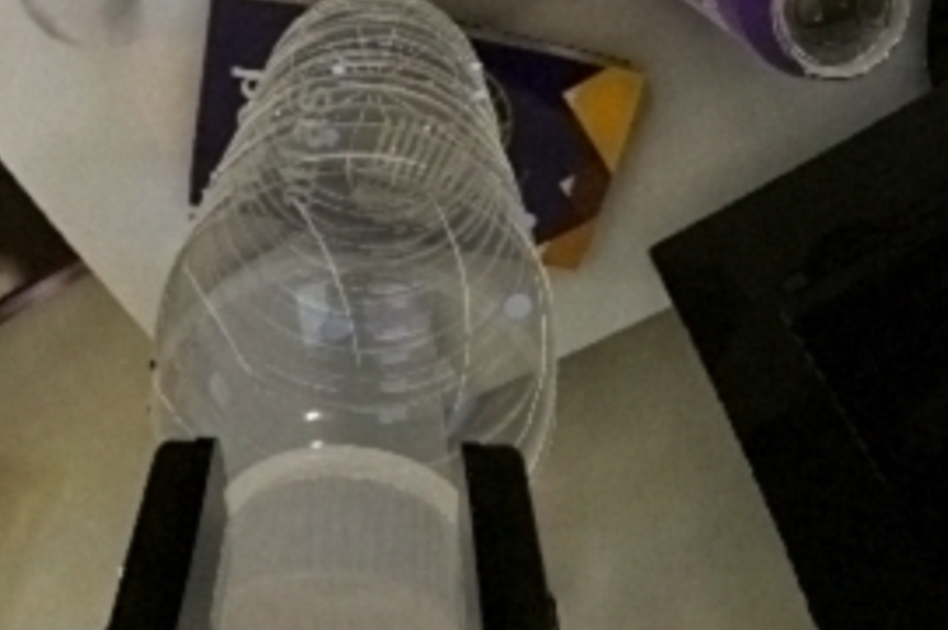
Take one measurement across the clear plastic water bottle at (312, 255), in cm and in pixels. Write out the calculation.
Real span ~ 5.3 cm
Edge pixels: (178, 249), (545, 266)
Span in pixels = sqrt((545 - 178)**2 + (266 - 249)**2) = 367 px
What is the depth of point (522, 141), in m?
0.359
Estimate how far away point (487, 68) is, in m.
0.342
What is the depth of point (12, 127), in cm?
38.1
